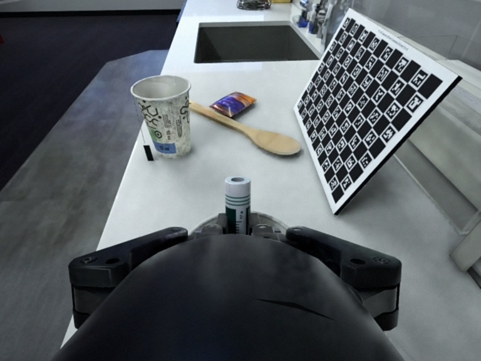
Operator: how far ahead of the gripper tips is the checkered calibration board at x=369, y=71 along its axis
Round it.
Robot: 20 cm
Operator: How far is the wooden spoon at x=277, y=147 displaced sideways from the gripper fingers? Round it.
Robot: Right by 7 cm
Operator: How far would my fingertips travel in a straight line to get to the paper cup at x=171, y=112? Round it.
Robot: 27 cm
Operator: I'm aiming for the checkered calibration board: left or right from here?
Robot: Right
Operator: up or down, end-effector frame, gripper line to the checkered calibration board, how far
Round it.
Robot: Up by 16 cm
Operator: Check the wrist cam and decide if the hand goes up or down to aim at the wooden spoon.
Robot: Up
